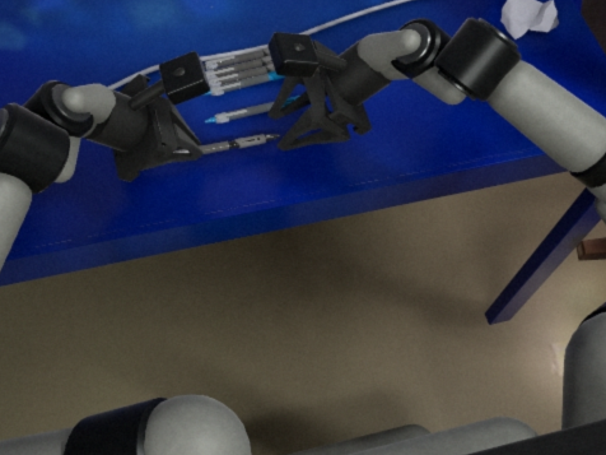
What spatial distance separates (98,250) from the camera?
32.67 inches

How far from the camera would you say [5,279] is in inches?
32.77

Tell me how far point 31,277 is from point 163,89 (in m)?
0.285

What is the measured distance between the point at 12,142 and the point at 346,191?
15.70 inches

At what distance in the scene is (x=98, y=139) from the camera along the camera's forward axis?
73.4 centimetres

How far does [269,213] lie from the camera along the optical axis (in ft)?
2.824

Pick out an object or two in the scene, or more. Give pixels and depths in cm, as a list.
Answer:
- white tissue paper [516, 15]: 98.8 cm

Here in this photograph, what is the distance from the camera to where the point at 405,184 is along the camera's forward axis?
888mm

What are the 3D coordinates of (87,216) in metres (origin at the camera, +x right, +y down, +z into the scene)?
(-0.244, -0.013, 0.827)

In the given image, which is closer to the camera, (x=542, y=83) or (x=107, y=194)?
(x=542, y=83)

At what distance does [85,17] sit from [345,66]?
40.3cm

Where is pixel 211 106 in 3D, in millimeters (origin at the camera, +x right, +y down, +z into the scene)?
(-114, -151, 911)

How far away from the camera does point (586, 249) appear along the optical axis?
1170mm

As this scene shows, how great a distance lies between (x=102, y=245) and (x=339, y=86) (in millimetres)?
317

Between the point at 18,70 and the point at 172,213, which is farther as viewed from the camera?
the point at 18,70

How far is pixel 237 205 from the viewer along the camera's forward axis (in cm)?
84.9

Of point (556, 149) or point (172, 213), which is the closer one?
point (556, 149)

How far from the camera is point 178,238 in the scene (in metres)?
0.857
